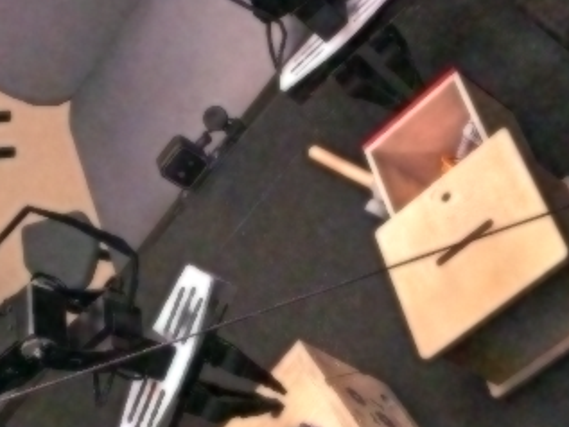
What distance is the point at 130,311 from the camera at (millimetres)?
998 mm or so.
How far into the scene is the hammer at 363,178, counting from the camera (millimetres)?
The hammer at 363,178 sits about 1398 mm away.
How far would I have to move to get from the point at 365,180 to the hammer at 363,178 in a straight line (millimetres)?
Best guess: 4 mm.
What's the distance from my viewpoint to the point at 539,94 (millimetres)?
About 1308 mm.
